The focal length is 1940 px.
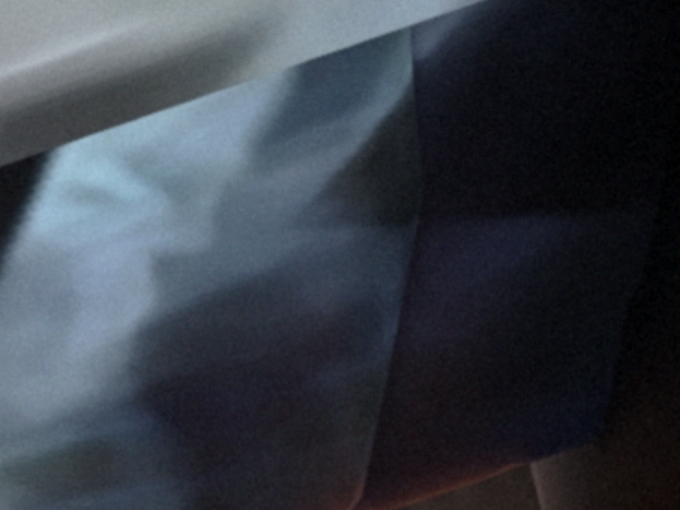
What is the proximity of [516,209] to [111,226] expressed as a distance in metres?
0.087

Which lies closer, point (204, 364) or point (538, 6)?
point (538, 6)

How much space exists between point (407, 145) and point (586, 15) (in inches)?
1.54

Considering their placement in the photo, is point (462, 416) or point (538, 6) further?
point (462, 416)

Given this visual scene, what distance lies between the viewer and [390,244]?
1.208 feet

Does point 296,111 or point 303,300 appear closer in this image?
point 296,111

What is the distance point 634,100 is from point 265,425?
10.6 cm

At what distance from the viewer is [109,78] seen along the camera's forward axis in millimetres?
200

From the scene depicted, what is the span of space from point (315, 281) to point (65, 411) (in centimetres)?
5.8

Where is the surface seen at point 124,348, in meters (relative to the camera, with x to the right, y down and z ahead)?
(-0.041, 0.018, 0.370)

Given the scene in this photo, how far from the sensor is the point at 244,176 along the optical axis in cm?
33.7

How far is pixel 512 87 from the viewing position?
1.155 feet

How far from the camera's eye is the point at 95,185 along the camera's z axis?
330mm

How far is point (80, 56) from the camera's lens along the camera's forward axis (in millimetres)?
192

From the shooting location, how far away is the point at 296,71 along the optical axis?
317mm

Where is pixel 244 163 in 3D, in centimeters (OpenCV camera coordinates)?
(-1.6, -1.6, 33.4)

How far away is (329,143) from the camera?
1.100 ft

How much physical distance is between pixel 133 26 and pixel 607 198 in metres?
0.214

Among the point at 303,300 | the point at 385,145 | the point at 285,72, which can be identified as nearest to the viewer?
the point at 285,72

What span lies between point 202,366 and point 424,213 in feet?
0.174

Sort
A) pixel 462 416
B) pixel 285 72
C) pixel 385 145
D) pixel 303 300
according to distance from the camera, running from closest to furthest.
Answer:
1. pixel 285 72
2. pixel 385 145
3. pixel 303 300
4. pixel 462 416

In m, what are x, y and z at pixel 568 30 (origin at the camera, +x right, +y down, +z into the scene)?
(0.040, -0.040, 0.344)

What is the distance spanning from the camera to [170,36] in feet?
0.639
